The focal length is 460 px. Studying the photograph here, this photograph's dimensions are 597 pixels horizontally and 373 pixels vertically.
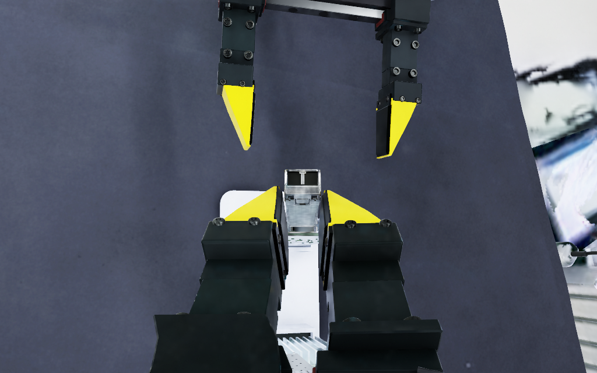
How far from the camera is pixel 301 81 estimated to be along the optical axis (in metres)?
0.400

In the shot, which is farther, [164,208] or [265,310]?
[164,208]

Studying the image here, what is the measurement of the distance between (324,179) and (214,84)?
0.400 ft

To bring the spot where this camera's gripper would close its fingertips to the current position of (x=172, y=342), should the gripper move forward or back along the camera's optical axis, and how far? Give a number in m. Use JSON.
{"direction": "back", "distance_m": 0.091}

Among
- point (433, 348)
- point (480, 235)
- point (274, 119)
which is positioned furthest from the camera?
point (480, 235)

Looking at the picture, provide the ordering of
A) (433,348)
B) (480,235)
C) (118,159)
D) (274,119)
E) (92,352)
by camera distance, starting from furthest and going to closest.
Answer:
(480,235)
(274,119)
(118,159)
(92,352)
(433,348)

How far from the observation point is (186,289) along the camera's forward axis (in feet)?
1.150

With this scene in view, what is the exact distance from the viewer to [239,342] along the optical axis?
3.62 inches

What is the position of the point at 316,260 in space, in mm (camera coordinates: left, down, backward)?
(-15, 60, -370)

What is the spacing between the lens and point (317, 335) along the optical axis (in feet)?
1.184

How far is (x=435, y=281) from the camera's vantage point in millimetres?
398

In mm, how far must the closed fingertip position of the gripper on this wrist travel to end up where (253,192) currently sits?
188

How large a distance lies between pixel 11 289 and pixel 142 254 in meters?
0.091

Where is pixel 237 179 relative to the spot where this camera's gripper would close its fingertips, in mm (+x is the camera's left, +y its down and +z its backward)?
(51, -13, -190)

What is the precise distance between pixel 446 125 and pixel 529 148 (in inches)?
3.53

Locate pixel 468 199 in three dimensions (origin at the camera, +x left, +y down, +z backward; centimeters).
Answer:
(-15.6, 1.2, -41.8)

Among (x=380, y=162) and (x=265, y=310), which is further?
(x=380, y=162)

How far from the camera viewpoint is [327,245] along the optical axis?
0.484 feet

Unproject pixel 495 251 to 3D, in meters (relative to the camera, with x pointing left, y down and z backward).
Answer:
(-0.180, 0.059, -0.416)

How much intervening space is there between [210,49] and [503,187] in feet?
0.968

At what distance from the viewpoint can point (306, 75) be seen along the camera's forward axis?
15.82 inches

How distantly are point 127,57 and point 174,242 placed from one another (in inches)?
6.08

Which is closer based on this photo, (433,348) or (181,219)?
(433,348)

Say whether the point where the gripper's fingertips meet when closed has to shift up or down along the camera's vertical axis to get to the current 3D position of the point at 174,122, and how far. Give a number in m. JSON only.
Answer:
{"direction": "up", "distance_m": 0.059}

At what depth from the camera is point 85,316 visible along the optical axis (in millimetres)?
332

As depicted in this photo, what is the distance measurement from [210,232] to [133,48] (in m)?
0.283

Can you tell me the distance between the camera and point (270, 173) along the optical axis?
0.380 metres
